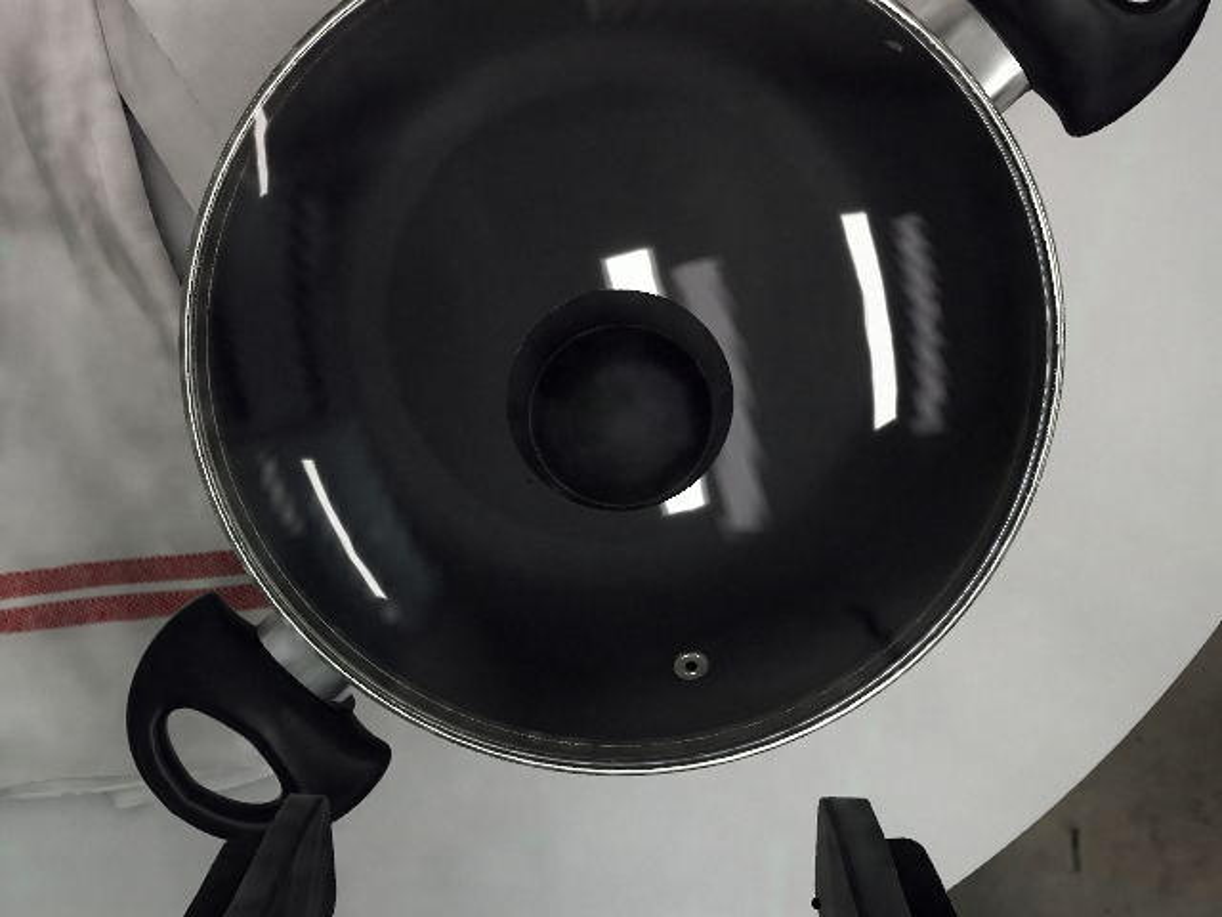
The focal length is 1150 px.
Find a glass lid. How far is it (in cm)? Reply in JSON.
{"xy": [428, 428], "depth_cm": 30.4}
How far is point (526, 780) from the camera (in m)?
0.479
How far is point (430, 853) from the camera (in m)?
0.488
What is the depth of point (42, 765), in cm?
46.1
